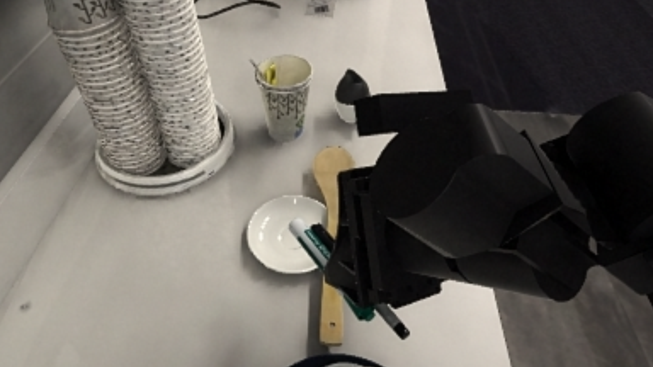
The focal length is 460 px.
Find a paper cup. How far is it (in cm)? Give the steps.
Location: (291, 106)
Edges: (283, 54), (283, 142)
Size in pixels = 142 - 54 = 88 px
Physical size ≈ 14.3 cm
Distance = focal length × physical size / size in pixels = 460 × 14.3 / 88 = 74.8 cm
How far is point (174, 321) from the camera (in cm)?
53.3
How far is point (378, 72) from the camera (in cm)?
89.3
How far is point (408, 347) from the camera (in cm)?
49.9
